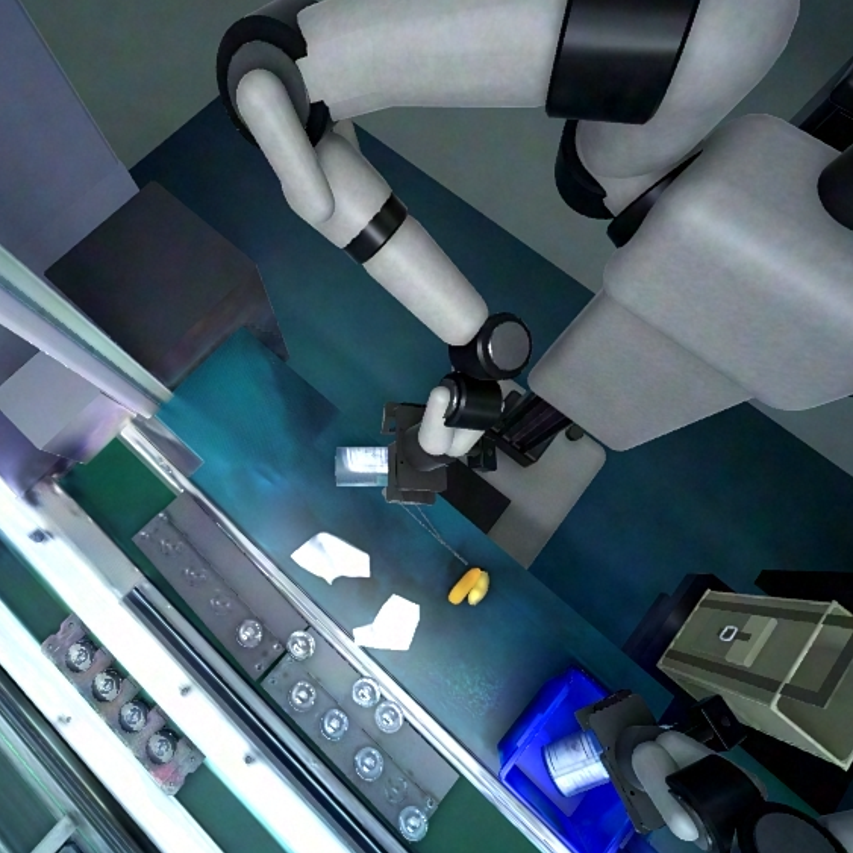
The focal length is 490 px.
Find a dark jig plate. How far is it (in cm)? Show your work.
Pixel: (411, 767)
Opposite edges: (284, 657), (436, 809)
Size in pixels = sqrt((436 - 284)^2 + (809 - 657)^2) = 215 px
Actual size: about 26.7 cm
Distance from the camera = focal length * actual size / size in pixels = 490 * 26.7 / 215 = 60.9 cm
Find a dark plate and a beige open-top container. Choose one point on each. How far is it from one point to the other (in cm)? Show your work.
Dark plate: pixel (199, 565), depth: about 70.2 cm
Beige open-top container: pixel (764, 662), depth: about 73.1 cm
Difference in the image plane: about 84.8 cm
Depth difference = 73.1 - 70.2 = 2.9 cm
Straight-line distance = sqrt(difference in the image plane^2 + depth difference^2) = sqrt(84.8^2 + 2.9^2) = 84.8 cm
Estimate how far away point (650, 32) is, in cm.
24.8
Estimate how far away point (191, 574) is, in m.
0.699
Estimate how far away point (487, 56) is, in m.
0.283
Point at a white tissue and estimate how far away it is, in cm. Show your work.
Pixel: (329, 553)
Opposite edges: (306, 543), (363, 577)
Size in pixels = sqrt((363 - 306)^2 + (577 - 543)^2) = 66 px
Actual size: about 9.7 cm
Distance from the camera = focal length * actual size / size in pixels = 490 * 9.7 / 66 = 72.0 cm
